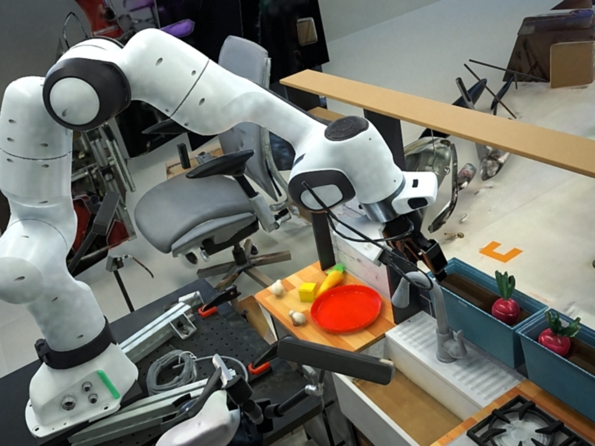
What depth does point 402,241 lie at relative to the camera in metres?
1.151

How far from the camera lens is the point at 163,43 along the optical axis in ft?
3.079

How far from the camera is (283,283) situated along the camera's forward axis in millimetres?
1802

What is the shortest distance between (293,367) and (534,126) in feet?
2.236

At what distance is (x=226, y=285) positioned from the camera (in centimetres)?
272.0

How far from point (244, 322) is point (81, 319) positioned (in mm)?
412

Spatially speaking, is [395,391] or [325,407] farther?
[325,407]

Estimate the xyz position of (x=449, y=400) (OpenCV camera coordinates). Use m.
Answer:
(0.329, 0.385, 1.383)

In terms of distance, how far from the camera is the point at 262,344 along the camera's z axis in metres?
1.379

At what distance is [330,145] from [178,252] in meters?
1.395

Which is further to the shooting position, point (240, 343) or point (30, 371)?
point (30, 371)

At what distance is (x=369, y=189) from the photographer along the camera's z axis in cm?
102.9

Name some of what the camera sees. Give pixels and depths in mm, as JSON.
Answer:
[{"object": "red plate", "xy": [333, 312], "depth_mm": 1633}, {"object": "grey faucet", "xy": [438, 304], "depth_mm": 1330}, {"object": "yellow toy vegetable", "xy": [331, 281], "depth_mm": 1706}, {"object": "red radish", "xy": [510, 309], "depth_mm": 1259}, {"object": "teal planter", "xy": [561, 384], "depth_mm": 1154}]

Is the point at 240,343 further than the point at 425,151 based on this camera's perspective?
No

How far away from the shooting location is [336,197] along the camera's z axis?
40.61 inches

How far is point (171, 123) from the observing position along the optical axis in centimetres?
270.5

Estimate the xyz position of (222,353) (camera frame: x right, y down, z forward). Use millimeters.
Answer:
(-159, 279, 1360)

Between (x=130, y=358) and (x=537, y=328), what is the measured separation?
2.777ft
